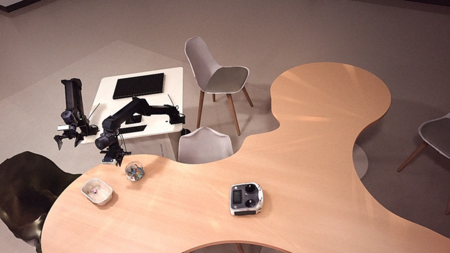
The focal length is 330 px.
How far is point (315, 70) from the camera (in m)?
2.535
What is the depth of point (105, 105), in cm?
245.4
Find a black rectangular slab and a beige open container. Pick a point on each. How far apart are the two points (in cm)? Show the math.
Black rectangular slab: pixel (134, 82), depth: about 261.0 cm
Beige open container: pixel (103, 189), depth: about 183.1 cm
Difference in the image plane: about 69.8 cm
Depth difference = 261.0 - 183.1 = 77.9 cm
Straight-line distance = sqrt(difference in the image plane^2 + depth difference^2) = sqrt(69.8^2 + 77.9^2) = 104.6 cm
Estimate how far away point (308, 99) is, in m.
2.268
